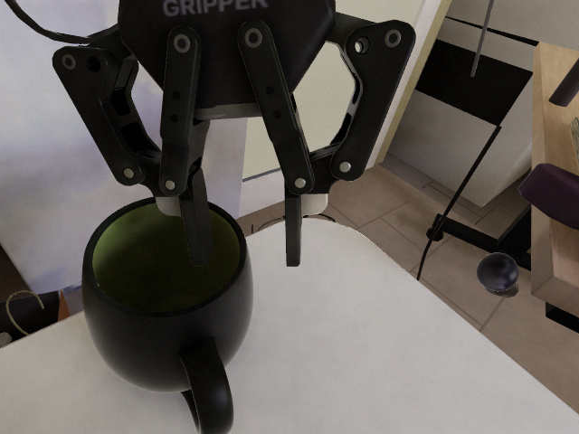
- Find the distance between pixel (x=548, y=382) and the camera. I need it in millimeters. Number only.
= 1133
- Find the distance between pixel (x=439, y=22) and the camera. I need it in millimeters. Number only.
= 1500
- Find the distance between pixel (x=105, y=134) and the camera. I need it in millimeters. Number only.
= 134
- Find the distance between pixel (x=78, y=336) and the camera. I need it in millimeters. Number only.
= 240
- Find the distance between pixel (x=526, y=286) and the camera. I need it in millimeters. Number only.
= 1445
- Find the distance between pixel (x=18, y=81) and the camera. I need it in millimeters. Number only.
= 595
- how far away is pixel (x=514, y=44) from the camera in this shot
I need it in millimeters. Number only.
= 1468
